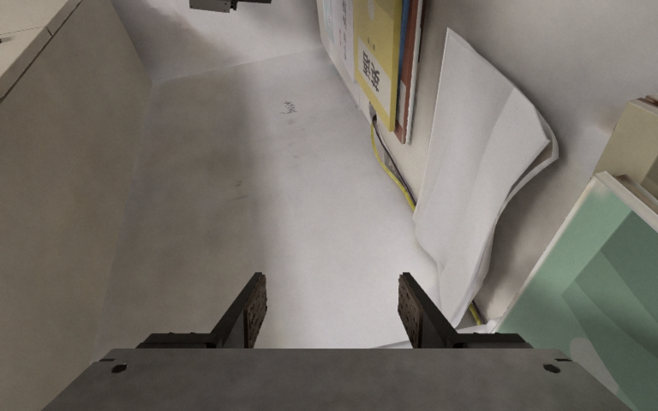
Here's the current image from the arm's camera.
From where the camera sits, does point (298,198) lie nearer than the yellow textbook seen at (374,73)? no
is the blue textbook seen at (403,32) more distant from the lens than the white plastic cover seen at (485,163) yes
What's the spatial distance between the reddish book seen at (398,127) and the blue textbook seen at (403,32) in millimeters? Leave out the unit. 154
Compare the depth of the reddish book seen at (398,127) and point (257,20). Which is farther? point (257,20)
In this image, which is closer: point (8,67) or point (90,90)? point (8,67)
